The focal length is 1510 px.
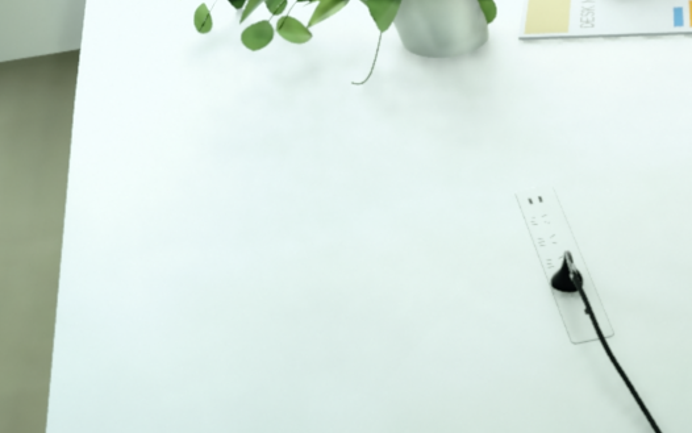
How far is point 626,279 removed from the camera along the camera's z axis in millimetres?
1618

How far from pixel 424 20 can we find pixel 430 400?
0.682 m

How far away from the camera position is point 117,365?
163.4cm

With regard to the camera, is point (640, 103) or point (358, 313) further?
point (640, 103)

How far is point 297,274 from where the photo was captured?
1716 mm

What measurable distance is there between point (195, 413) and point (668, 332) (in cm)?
49.4

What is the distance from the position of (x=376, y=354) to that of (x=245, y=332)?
156mm

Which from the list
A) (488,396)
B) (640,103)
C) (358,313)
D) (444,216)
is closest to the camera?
(488,396)

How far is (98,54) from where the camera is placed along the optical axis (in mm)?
2215

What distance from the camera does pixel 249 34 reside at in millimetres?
2020

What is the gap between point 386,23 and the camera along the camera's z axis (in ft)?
6.291

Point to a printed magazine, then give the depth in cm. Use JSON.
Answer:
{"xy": [591, 11], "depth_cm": 209.6}

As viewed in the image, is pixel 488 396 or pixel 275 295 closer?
pixel 488 396

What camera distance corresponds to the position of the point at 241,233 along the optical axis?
1.797 meters

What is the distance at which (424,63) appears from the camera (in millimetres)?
2057

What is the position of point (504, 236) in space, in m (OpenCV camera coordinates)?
(0.181, 0.023, 1.715)

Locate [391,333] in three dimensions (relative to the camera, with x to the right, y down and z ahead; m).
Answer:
(0.048, 0.125, 1.606)

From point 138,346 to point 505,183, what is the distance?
18.74 inches
